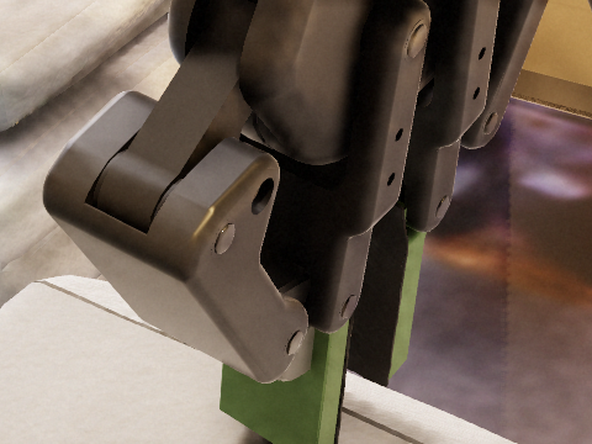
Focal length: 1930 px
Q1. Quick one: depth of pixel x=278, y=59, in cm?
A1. 27.5 cm

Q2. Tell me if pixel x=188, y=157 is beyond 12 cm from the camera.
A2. Yes

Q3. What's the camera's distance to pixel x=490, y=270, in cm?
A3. 51.8 cm

